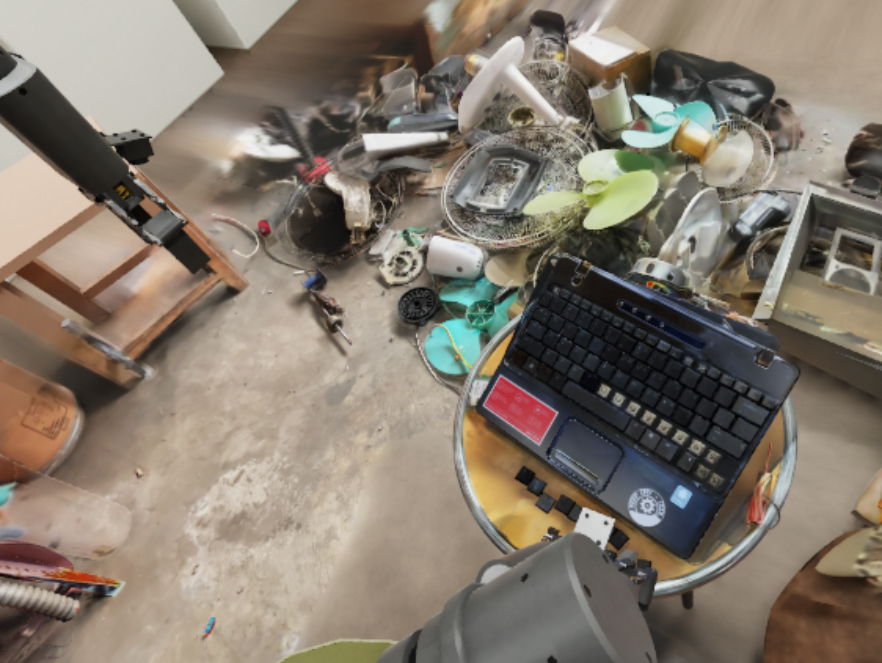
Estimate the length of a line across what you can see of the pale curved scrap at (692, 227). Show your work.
Actual span ≈ 16.3 cm
Opposite edges: (654, 208), (718, 240)
Apparent span = sqrt((718 - 654)^2 + (240 - 208)^2) = 72 px
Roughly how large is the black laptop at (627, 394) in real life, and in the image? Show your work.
Actual span ≈ 27.4 cm
Opposite edges: (519, 329), (745, 465)
Apparent span = sqrt((745 - 519)^2 + (465 - 329)^2) = 264 px
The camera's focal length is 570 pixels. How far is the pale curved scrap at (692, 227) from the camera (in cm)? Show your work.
Distance = focal length * actual span / apparent span = 570 * 16.3 / 72 = 129.0 cm
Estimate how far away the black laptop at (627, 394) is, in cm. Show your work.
Distance = focal length * actual span / apparent span = 570 * 27.4 / 264 = 59.2 cm
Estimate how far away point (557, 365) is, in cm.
62.2
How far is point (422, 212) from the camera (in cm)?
169.2
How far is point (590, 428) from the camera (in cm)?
59.7
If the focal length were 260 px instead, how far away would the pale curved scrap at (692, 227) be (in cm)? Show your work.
Distance = focal length * actual span / apparent span = 260 * 16.3 / 72 = 58.9 cm
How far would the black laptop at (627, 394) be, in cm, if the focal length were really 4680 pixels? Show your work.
Distance = focal length * actual span / apparent span = 4680 * 27.4 / 264 = 485.7 cm
